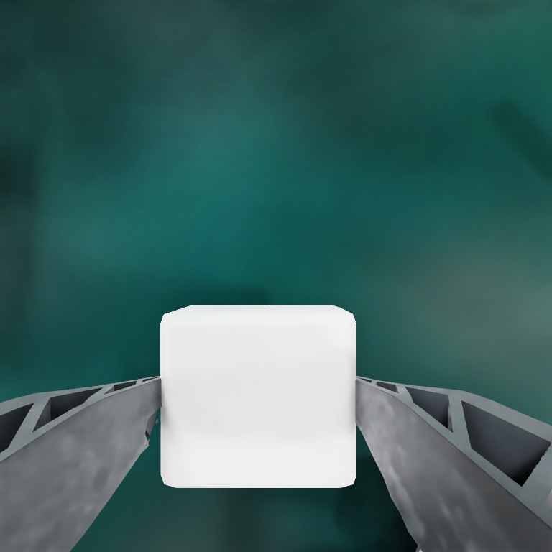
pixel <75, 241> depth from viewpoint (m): 0.12
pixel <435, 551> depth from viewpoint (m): 0.04
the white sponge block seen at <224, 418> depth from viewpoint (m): 0.07
